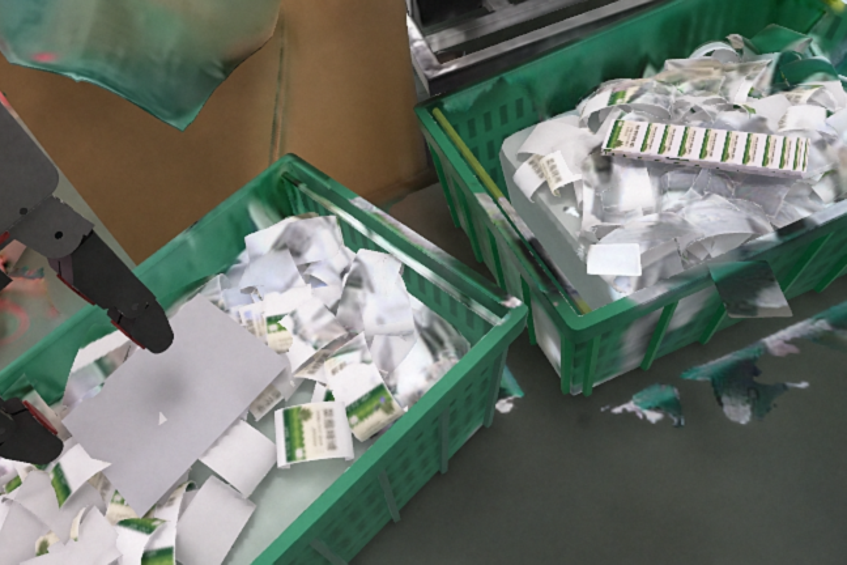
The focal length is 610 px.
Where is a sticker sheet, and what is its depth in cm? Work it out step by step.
Location: (204, 369)
Endpoints: (107, 462), (239, 324)
Span in the image = √((239 − 107)² + (462 − 324)²) = 191 px
True span ≈ 18.3 cm
Depth = focal length × true span ÷ span in the image = 610 × 18.3 ÷ 191 = 58.4 cm
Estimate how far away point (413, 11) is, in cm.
102.3
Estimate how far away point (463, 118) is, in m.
0.83
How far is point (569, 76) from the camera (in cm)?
83.8
